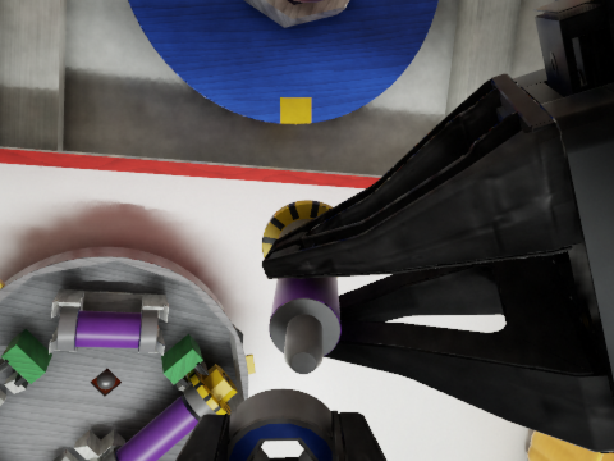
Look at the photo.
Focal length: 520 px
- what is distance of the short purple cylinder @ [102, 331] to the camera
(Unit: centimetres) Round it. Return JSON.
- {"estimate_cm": 25}
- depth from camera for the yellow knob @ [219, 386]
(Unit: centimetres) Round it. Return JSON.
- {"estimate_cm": 27}
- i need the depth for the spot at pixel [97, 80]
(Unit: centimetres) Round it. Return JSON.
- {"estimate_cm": 27}
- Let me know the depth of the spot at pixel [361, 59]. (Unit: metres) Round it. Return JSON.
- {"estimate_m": 0.28}
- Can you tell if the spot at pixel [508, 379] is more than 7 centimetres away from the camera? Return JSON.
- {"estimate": true}
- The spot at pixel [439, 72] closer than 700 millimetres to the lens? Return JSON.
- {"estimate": true}
